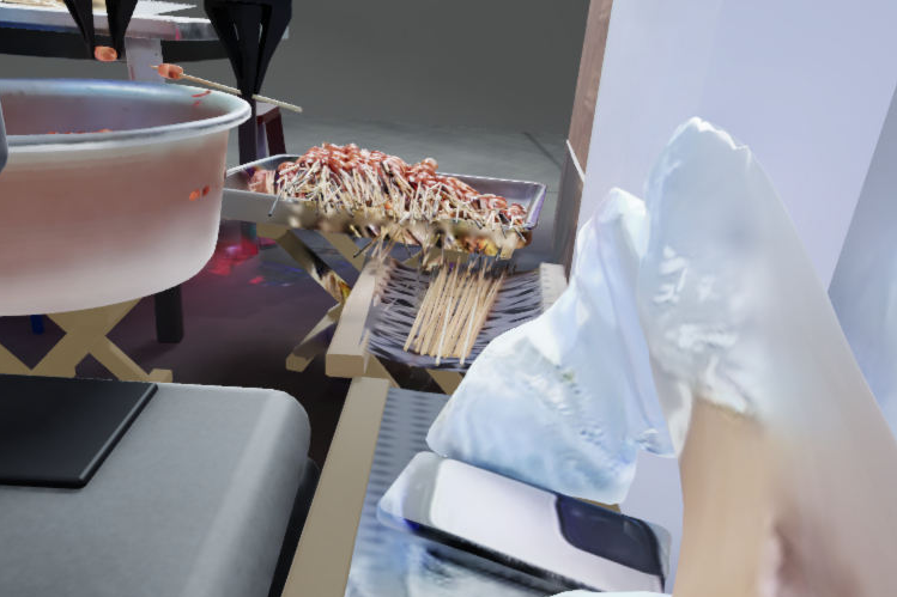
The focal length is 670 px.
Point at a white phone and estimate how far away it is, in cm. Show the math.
Position in the image: (511, 521)
Edge pixels: (392, 483), (668, 574)
Size in pixels = √((668 − 392)² + (574 − 483)²) = 291 px
True size ≈ 17.0 cm
Depth = focal length × true size / size in pixels = 670 × 17.0 / 291 = 39.1 cm
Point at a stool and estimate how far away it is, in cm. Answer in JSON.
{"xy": [316, 340], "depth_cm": 104.6}
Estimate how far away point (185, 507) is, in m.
0.47
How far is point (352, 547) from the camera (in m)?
0.39
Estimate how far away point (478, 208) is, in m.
0.92
